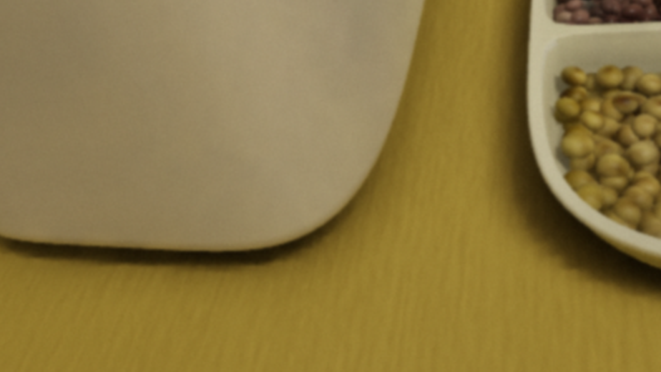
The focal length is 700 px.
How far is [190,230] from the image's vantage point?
16.7 centimetres

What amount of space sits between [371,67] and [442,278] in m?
0.053

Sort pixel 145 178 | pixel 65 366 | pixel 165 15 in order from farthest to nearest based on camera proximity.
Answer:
1. pixel 65 366
2. pixel 145 178
3. pixel 165 15

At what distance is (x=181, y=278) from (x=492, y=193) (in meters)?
0.085

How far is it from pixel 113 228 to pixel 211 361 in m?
0.040

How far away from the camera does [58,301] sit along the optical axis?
0.626ft

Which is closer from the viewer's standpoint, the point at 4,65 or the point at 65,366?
the point at 4,65

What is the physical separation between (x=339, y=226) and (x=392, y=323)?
0.034 meters

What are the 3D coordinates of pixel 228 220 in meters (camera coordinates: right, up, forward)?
(-0.024, -0.008, 0.162)

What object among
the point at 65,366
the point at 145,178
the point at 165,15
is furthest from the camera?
the point at 65,366

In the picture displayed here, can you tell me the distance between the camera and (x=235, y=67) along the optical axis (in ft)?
0.433

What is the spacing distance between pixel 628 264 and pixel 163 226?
0.356ft

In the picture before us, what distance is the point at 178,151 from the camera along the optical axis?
14.6cm

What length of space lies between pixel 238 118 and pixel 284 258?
0.055 meters

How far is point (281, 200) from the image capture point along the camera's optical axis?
159 mm

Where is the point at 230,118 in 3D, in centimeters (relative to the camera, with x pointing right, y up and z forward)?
(-2.0, 1.3, 14.0)

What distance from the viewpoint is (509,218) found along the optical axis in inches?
6.99

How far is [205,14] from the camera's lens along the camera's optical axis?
0.123m

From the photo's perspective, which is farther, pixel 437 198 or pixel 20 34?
pixel 437 198

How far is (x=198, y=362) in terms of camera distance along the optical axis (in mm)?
168

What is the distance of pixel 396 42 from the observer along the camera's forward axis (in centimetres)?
18.6

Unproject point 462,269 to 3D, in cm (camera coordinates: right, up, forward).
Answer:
(3.2, -2.0, 17.0)

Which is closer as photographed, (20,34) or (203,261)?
(20,34)
